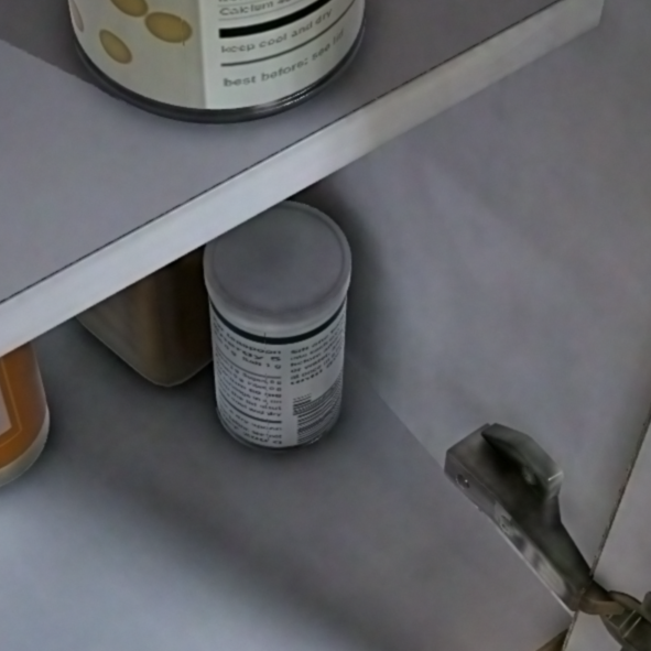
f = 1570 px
<question>Taking pixel (x=642, y=79) as the reference, how far behind it is pixel (x=257, y=446) in depth?</question>
<answer>~258 millimeters.</answer>
<question>what depth is pixel (x=467, y=445) at</question>
<answer>~596 millimeters.</answer>
<question>Work out how far pixel (x=144, y=91) is from the camera's viewpoint.</question>
<answer>~370 millimeters.</answer>
<question>distance between pixel (x=105, y=621) and pixel (x=89, y=378)?</question>
<answer>~116 millimeters.</answer>
<question>Pixel (x=410, y=545) is less than 900 millimeters from camera, true? Return a boolean.</question>
<answer>True</answer>
<question>Compute the depth of pixel (x=89, y=378) in camera coordinates.</question>
<answer>~696 millimeters.</answer>
